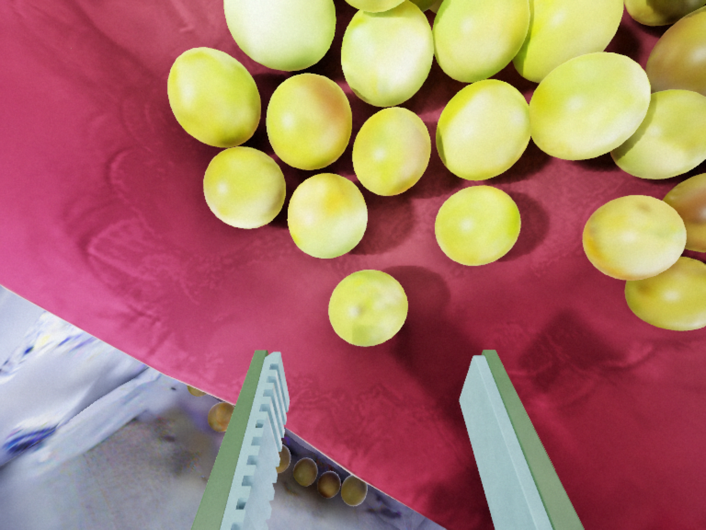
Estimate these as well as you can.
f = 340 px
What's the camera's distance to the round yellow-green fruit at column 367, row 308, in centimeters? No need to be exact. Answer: 12 cm or so.
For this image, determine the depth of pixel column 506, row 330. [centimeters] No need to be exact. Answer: Looks like 15 cm.
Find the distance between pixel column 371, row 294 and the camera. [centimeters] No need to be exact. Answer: That's 13 cm.
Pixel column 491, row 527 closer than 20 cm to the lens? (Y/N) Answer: Y
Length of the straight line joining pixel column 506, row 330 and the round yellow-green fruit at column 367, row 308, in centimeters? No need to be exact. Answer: About 7 cm.
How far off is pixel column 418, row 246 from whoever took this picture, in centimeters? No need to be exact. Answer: Estimated at 16 cm.
